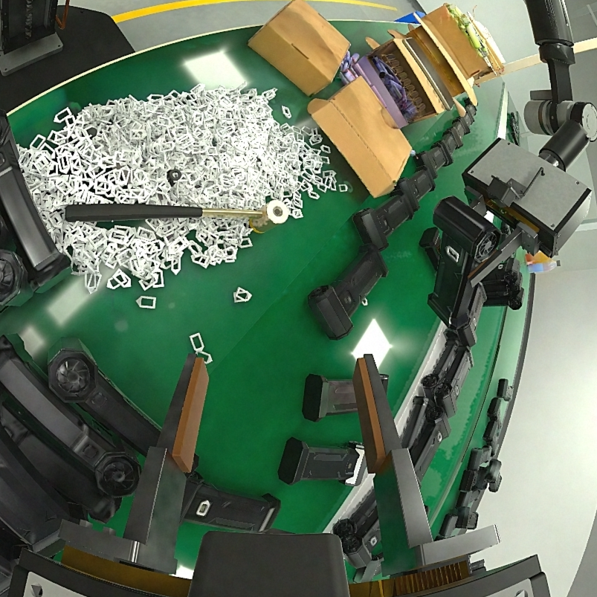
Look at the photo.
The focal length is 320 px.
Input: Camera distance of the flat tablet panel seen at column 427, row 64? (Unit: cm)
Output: 46.4 cm
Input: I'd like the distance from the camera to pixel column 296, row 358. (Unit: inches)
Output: 16.2 in
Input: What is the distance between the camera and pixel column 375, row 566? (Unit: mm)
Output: 464 mm
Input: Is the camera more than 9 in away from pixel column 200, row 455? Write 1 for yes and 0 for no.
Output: 1
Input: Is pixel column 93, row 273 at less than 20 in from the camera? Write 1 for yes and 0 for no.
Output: 1
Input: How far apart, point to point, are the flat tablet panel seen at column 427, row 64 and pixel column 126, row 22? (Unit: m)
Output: 1.231 m
